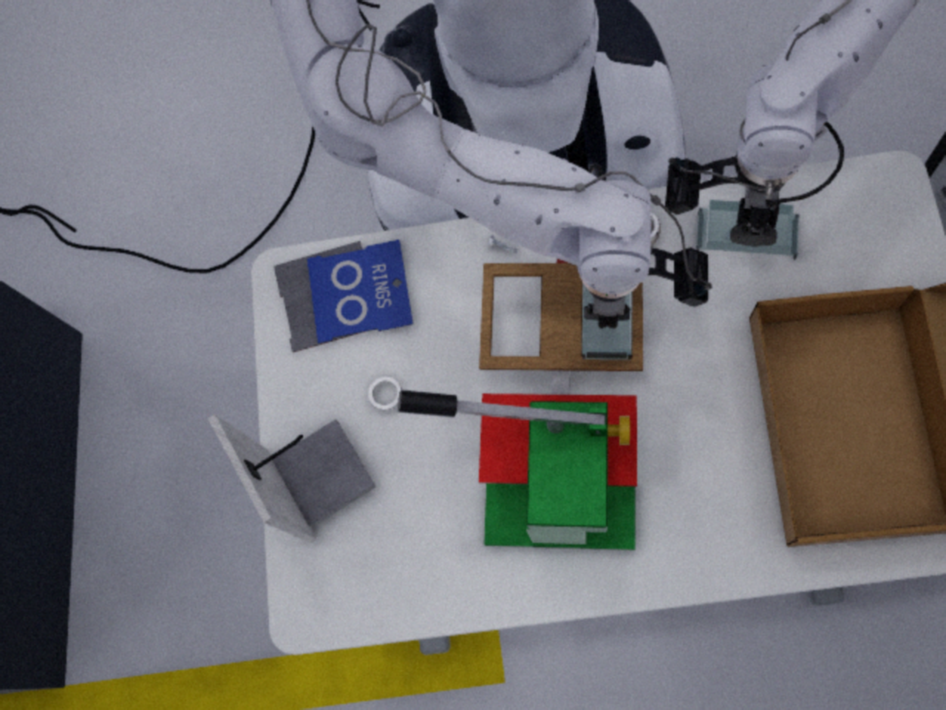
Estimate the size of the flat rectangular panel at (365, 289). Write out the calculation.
Physical size ≈ 14.2 cm
Edge pixels: (312, 300), (406, 282)
Size in the image = √((406 - 312)² + (300 - 282)²) = 96 px
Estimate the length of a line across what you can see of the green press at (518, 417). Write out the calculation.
Physical size ≈ 38.5 cm
Edge pixels: (515, 547), (523, 263)
Size in the image = √((523 - 515)² + (547 - 263)²) = 284 px
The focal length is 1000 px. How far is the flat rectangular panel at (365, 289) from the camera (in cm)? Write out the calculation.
Distance = focal length × physical size / size in the image = 1000 × 14.2 / 96 = 147.9 cm
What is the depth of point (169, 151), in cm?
240.7
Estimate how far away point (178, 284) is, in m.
2.294
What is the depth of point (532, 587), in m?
1.326
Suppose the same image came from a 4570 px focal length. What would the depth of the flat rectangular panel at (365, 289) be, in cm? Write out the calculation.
Distance = focal length × physical size / size in the image = 4570 × 14.2 / 96 = 676.0 cm
